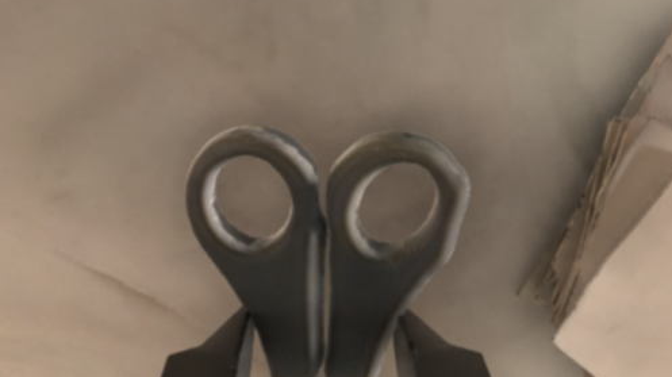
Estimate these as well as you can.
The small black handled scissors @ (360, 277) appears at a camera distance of 16.6 cm.
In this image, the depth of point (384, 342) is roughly 17.5 cm.
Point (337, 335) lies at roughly 17.4 cm from the camera.
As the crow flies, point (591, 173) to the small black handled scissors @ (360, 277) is 6.2 cm.
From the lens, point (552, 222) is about 19.3 cm away.
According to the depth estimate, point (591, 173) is 18.7 cm from the camera.
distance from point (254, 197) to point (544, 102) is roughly 6.9 cm
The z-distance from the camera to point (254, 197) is 18.9 cm.
